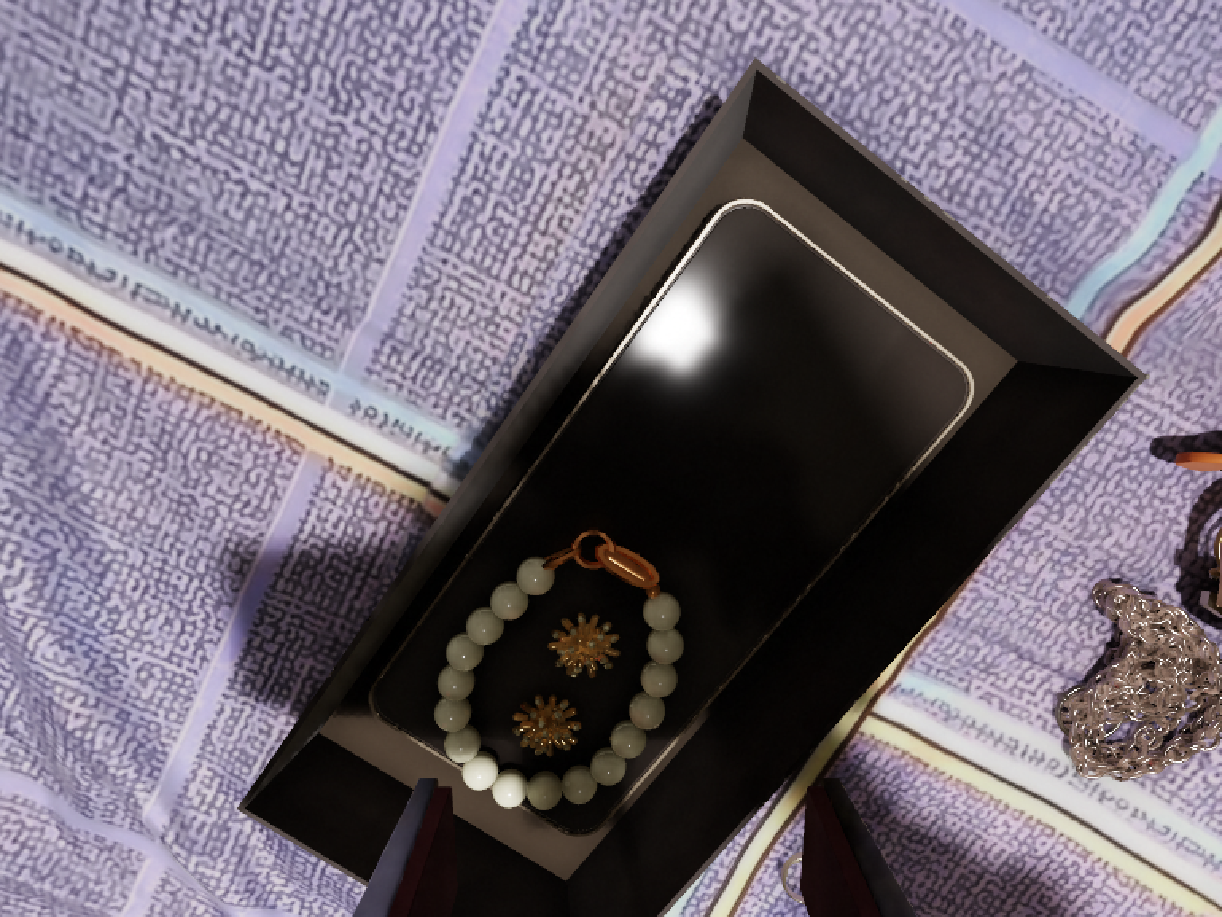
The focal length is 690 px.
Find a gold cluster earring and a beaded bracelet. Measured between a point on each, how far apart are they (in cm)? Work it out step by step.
Gold cluster earring: pixel (549, 721), depth ≈ 18.4 cm
Beaded bracelet: pixel (611, 764), depth ≈ 18.2 cm
Offset across the image ≈ 1.9 cm
Depth offset = 18.4 − 18.2 = 0.2 cm
Total distance = √(offset across the image² + depth offset²) = √(1.9² + 0.2²) = 1.9 cm
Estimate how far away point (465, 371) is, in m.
0.18
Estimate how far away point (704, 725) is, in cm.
19.8
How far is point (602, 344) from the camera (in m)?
0.17
